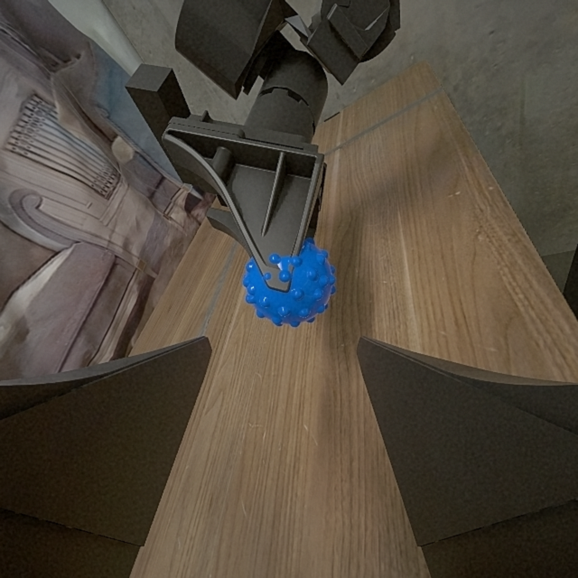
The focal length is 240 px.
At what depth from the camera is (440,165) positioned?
1.170ft

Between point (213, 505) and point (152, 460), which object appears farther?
point (213, 505)

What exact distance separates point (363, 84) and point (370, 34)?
2.130ft

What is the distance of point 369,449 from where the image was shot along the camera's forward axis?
0.688 ft

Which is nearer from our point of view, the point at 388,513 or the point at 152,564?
the point at 388,513

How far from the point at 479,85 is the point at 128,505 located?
0.96 metres

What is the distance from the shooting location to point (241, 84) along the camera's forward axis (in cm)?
19.3

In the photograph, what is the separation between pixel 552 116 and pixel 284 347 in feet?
3.07

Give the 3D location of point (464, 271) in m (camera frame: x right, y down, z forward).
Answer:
(0.180, -0.018, 0.250)

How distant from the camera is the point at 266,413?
0.29 metres

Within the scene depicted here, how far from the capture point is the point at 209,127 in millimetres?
147

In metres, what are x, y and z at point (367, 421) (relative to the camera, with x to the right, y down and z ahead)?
(0.071, 0.121, 0.223)

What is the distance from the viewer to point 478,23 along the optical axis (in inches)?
21.28

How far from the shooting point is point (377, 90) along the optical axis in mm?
645

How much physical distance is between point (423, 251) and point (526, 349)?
0.457 feet

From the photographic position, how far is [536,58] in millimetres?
566

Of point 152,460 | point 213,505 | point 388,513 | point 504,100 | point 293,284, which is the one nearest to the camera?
point 152,460
